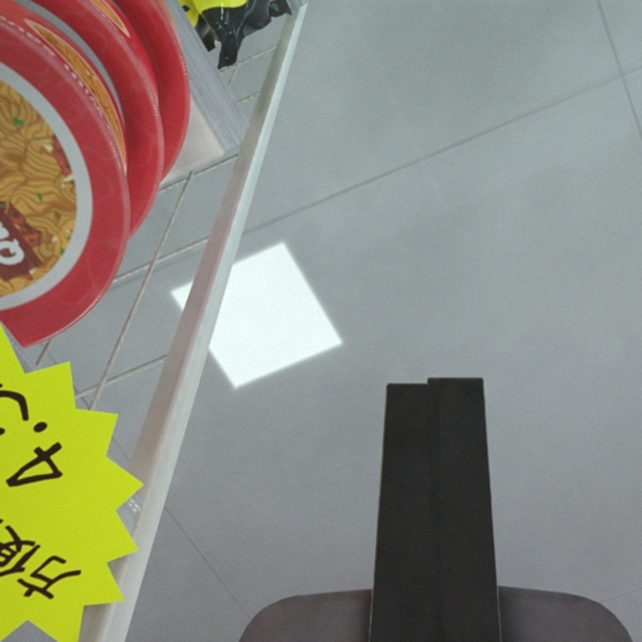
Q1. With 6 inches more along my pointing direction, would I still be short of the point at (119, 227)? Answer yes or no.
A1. Yes.

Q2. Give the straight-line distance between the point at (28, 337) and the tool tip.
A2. 14.5 inches.

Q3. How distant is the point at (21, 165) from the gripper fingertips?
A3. 13.2 inches.

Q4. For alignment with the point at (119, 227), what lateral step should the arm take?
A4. 5.3 inches to the left.

